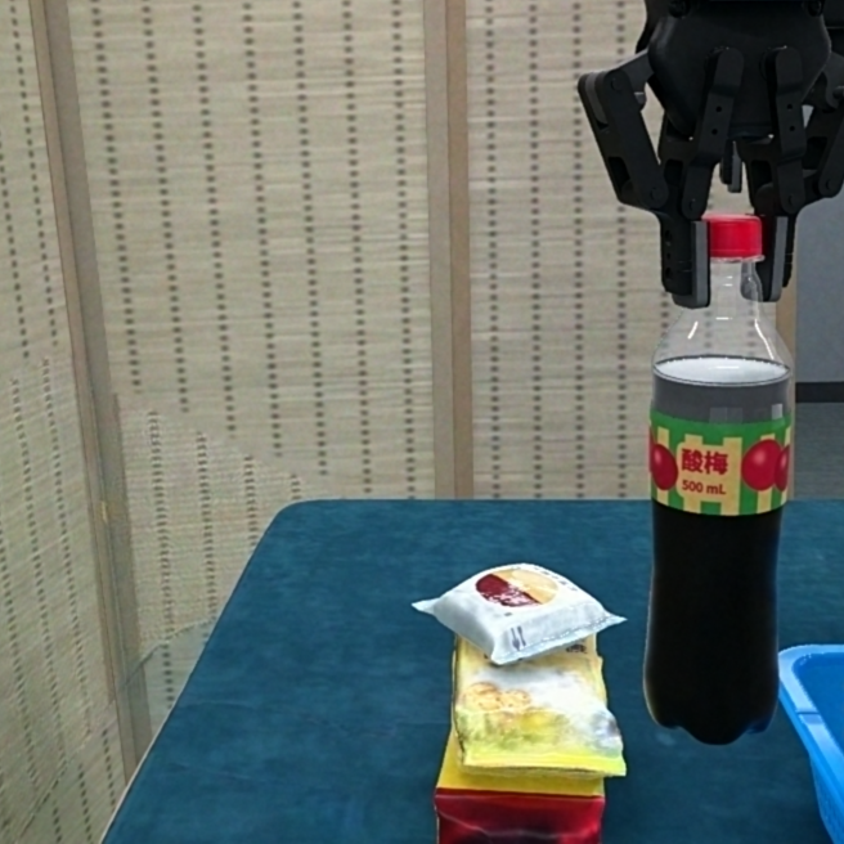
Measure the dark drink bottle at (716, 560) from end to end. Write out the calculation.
Real size: about 22.0 cm
Edges: (713, 744), (723, 258)
Apparent size = sqrt((723 - 713)^2 + (744 - 258)^2) = 486 px
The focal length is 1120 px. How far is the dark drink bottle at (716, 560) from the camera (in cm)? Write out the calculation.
Distance from the camera = focal length * real size / apparent size = 1120 * 22.0 / 486 = 50.7 cm
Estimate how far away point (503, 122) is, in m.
1.427
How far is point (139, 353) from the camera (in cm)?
149.1
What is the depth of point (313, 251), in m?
1.469
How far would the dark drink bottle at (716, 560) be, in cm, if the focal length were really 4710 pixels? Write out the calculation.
Distance from the camera = focal length * real size / apparent size = 4710 * 22.0 / 486 = 213.2 cm
